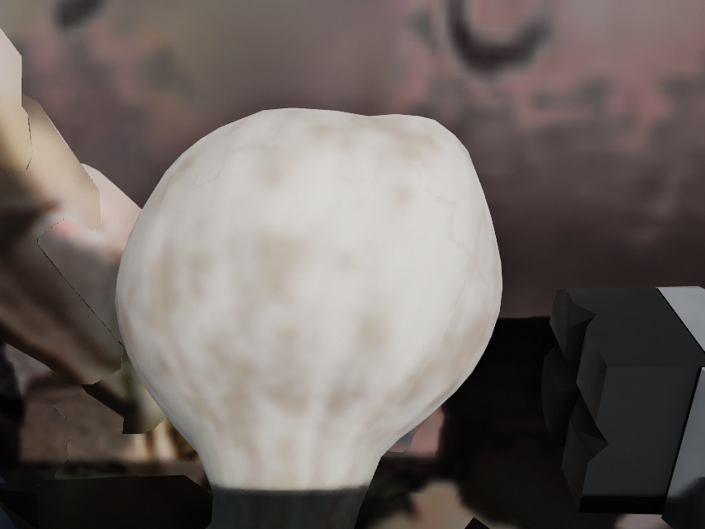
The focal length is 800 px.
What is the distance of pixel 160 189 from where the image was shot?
84 mm

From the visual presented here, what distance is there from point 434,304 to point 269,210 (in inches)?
0.72

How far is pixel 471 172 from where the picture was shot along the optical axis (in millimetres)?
82

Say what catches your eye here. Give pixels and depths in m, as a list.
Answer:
- white garlic bulb [288, 384]: 0.080 m

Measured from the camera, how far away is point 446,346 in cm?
8.1

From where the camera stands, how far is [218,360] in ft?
0.26

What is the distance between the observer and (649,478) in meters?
0.08

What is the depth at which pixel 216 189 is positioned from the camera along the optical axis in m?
0.08

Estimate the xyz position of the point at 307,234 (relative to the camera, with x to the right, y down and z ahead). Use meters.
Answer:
(-0.004, -0.003, 0.073)

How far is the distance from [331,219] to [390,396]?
2.0cm

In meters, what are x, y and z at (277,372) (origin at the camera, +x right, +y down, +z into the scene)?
(-0.007, 0.011, 0.079)

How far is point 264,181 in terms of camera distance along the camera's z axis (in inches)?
2.90

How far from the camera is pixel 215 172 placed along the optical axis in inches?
3.04

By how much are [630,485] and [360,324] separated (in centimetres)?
3.0

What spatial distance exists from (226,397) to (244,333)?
1.0 centimetres
